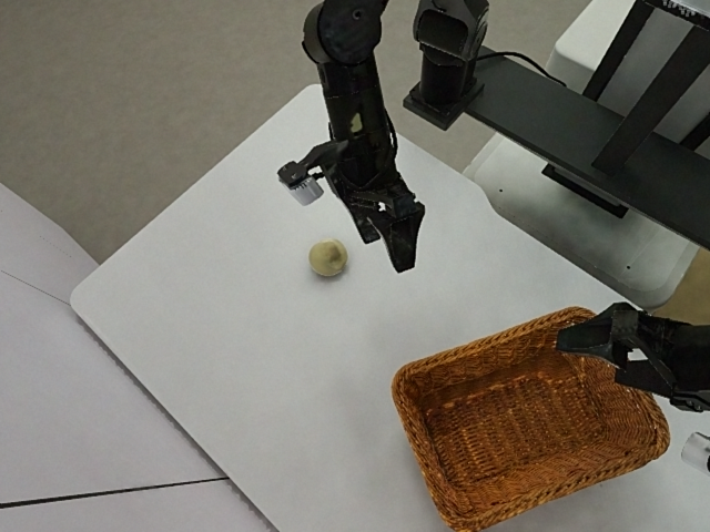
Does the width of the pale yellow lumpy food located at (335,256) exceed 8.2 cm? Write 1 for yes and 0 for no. 0
